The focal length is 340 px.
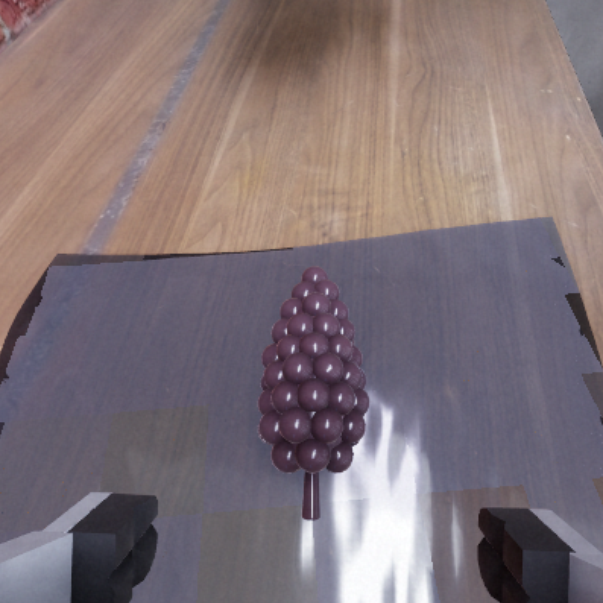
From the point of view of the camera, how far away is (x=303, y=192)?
33.0cm

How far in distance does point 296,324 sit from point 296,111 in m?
0.31

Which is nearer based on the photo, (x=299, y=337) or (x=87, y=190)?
(x=299, y=337)

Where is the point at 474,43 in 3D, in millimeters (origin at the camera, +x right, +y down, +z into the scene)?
(232, -342, 458)

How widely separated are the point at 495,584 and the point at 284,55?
54.6cm

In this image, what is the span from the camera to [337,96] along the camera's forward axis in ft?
1.34

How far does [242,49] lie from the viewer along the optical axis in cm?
46.8

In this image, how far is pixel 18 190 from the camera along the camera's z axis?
34.5 cm

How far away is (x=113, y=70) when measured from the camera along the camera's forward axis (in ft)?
1.48

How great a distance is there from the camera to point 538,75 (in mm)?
416

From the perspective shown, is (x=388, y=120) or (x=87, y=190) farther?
(x=388, y=120)

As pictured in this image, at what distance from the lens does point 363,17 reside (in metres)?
0.50

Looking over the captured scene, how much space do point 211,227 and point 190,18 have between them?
1.341 feet

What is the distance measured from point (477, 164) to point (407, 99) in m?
0.12

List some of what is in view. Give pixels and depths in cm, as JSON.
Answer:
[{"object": "toy grapes", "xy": [325, 400], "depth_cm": 16.8}]

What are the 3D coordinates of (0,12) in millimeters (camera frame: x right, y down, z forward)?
(-392, -379, 474)

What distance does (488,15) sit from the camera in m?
0.49
